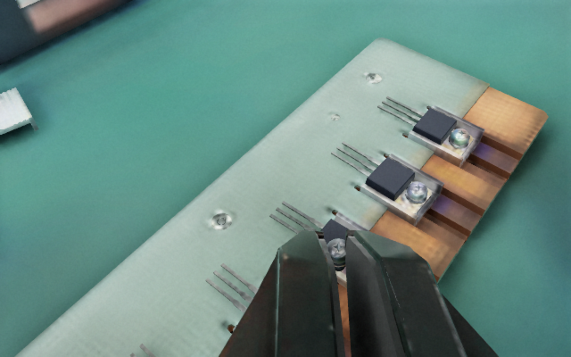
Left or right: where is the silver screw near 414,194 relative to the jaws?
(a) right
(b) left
(a)
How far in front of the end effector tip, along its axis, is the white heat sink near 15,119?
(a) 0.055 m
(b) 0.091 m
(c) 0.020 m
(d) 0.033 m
(a)
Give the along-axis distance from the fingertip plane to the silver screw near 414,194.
0.026 m.
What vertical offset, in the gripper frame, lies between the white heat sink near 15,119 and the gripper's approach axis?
0.007 m up.
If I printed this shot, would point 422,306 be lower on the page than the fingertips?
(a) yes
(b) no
(a)
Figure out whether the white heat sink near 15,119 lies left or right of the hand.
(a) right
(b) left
(b)
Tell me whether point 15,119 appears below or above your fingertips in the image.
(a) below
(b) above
(b)
